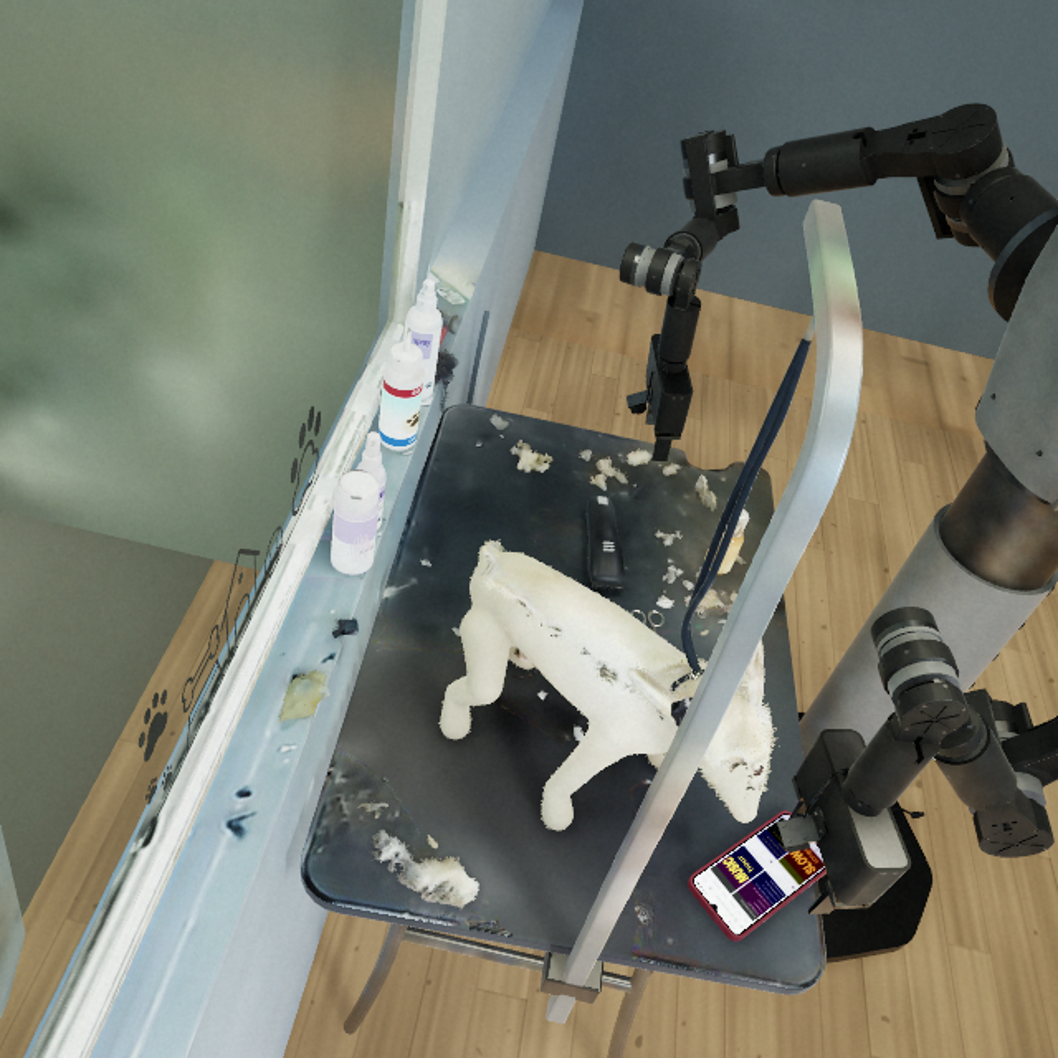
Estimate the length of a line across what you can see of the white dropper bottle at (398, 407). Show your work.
Real span ≈ 5.1 cm
Opposite edges: (380, 406), (419, 410)
Span in the image = √((419 - 380)² + (410 - 406)²) = 39 px
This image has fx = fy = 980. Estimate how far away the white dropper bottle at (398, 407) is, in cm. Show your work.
Distance from the camera = focal length × real span / span in the image = 980 × 5.1 / 39 = 128.2 cm
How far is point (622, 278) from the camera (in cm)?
135.3
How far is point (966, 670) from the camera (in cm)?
142.4
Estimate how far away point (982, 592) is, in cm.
131.7
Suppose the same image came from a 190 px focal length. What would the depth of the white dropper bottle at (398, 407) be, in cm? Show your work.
Distance from the camera = focal length × real span / span in the image = 190 × 5.1 / 39 = 24.8 cm
